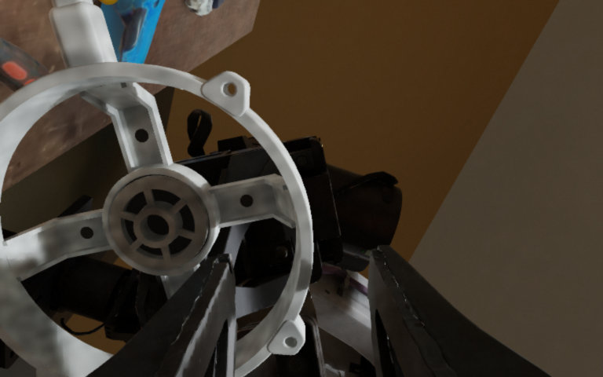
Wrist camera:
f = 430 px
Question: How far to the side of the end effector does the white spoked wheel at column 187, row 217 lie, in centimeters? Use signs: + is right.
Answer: -3.2

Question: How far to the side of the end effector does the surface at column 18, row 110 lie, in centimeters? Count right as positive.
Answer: -6.4

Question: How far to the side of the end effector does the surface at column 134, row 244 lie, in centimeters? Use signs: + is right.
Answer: -4.7

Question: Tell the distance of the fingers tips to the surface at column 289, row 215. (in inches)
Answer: 0.9

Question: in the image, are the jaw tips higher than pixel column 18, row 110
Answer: no

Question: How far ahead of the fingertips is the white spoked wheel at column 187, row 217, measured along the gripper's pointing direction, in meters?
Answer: 0.029

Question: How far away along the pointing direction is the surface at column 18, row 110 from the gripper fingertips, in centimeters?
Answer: 2.3

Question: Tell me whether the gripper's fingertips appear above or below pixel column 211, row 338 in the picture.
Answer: above

